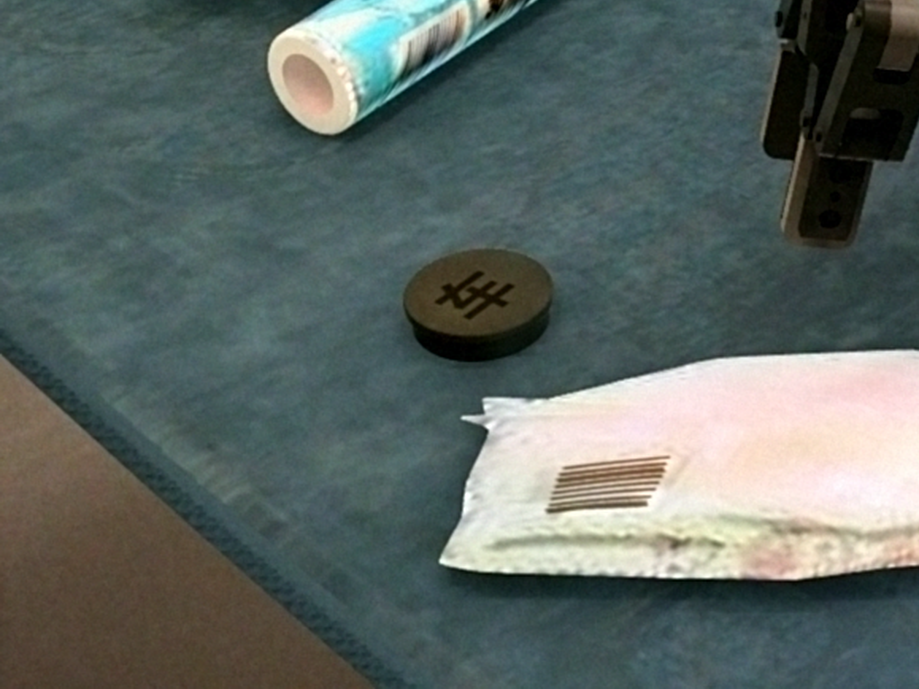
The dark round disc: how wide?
5.2 cm
